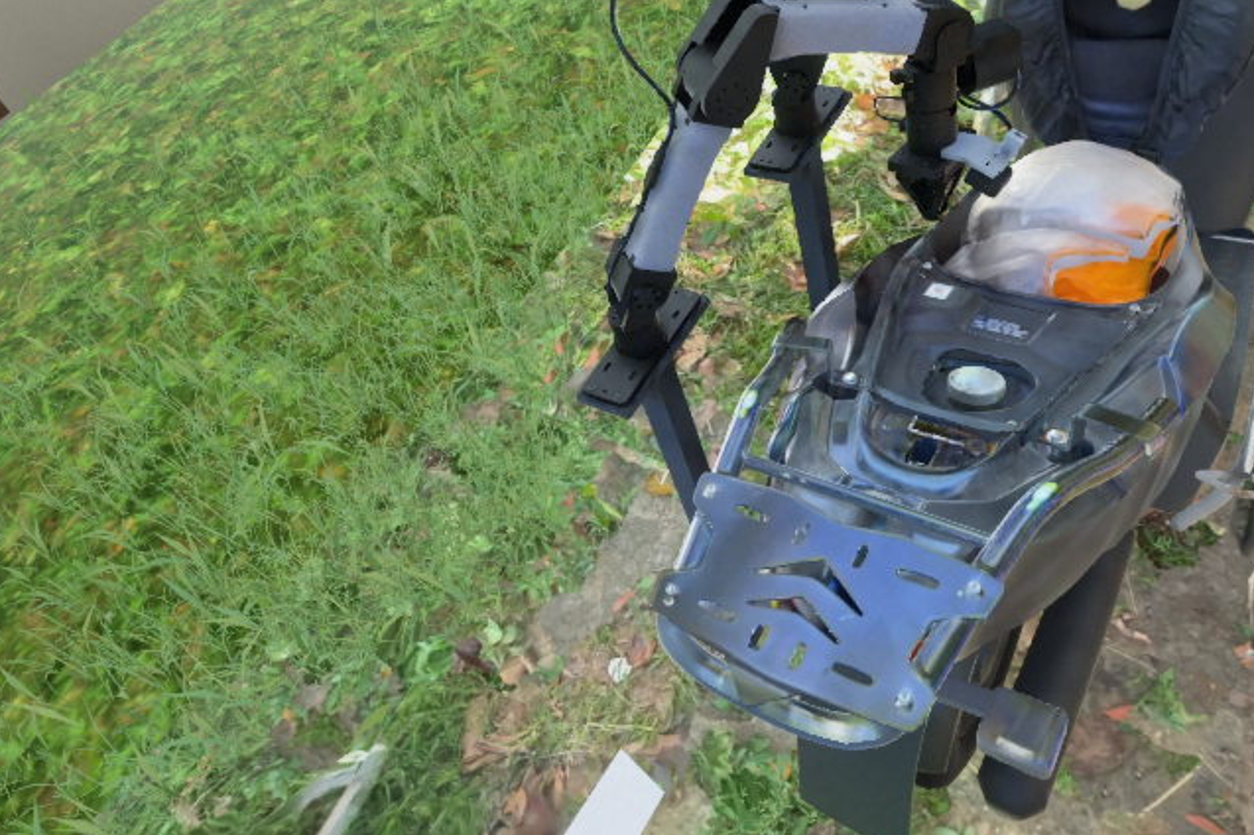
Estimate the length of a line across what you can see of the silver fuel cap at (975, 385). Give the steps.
Real size ≈ 6.1 cm
Endpoints: (947, 385), (1005, 385)
Size in the image = 1005 - 947 = 58 px
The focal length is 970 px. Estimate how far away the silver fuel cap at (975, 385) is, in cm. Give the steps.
Depth = focal length * real size / size in the image = 970 * 6.1 / 58 = 102.0 cm
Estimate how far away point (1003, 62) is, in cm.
109.0
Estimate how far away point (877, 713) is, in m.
0.735
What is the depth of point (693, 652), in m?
0.810
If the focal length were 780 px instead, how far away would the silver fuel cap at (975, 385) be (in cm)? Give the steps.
Depth = focal length * real size / size in the image = 780 * 6.1 / 58 = 82.0 cm
